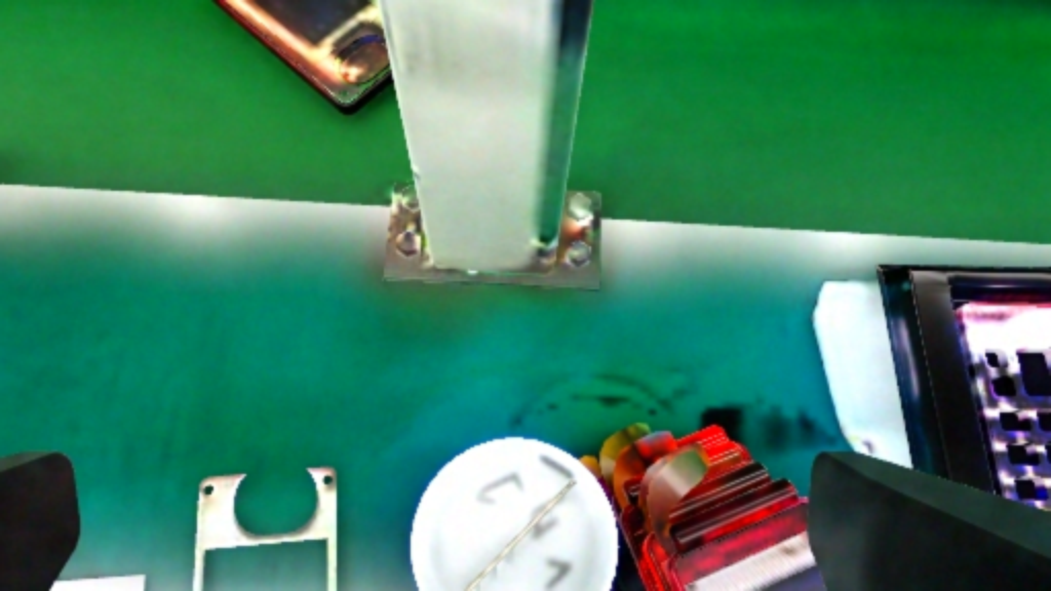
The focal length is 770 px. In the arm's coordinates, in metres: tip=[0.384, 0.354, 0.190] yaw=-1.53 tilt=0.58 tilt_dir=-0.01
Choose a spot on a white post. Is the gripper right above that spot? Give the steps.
White post: at (462, 95)
Spot straight below the gripper: (477, 567)
Error right in the image: about -0.005 m
Error up in the image: about 0.116 m
Image right, in the arm's axes = (cos(yaw), sin(yaw)) = (cos(-1.53), sin(-1.53)) = (0.041, -0.999)
Image up, in the arm's axes = (-sin(yaw), cos(yaw)) = (0.999, 0.041)
Move = error right * image right + error up * image up = -0.005 * (0.041, -0.999) + 0.116 * (0.999, 0.041) = (0.116, 0.010) m
New position = tip + move = (0.384, 0.354) + (0.116, 0.010) = (0.500, 0.364) m
Distance to move = sqrt(0.116^2 + 0.010^2) = 0.116 m
Lined up (within 0.02 m)? 0.116 >= 0.02, so no
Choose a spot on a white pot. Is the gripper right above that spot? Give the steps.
White pot: at (477, 514)
Spot straight below the gripper: (477, 567)
Error right in the image: about 0.000 m
Error up in the image: about 0.016 m
Image right, in the arm's axes = (cos(yaw), sin(yaw)) = (cos(-1.53), sin(-1.53)) = (0.041, -0.999)
Image up, in the arm's axes = (-sin(yaw), cos(yaw)) = (0.999, 0.041)
Move = error right * image right + error up * image up = 0.000 * (0.041, -0.999) + 0.016 * (0.999, 0.041) = (0.016, 0.001) m
New position = tip + move = (0.384, 0.354) + (0.016, 0.001) = (0.400, 0.355) m
Distance to move = sqrt(0.016^2 + 0.001^2) = 0.016 m
Lined up (within 0.02 m)? 0.016 < 0.02, so yes
